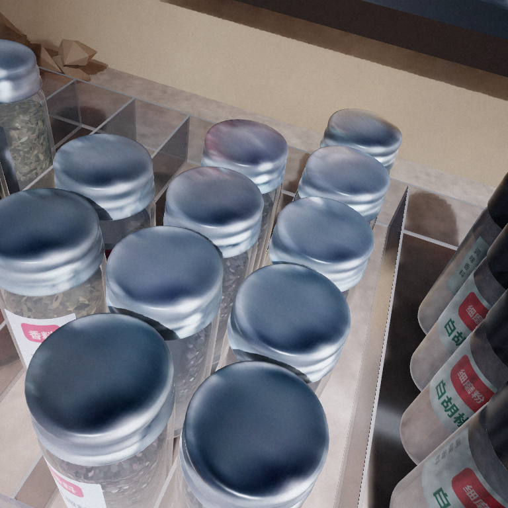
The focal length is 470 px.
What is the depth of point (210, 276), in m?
0.166
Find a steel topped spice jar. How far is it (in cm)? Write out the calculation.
Position in the image: (257, 410)
Endpoints: (180, 434), (329, 434)
Size in the image = 329 − 180 = 149 px
Actual size ≈ 4.1 cm
Depth = focal length × actual size / size in the image = 470 × 4.1 / 149 = 12.9 cm
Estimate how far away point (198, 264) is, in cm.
16.8
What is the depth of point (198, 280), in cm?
16.3
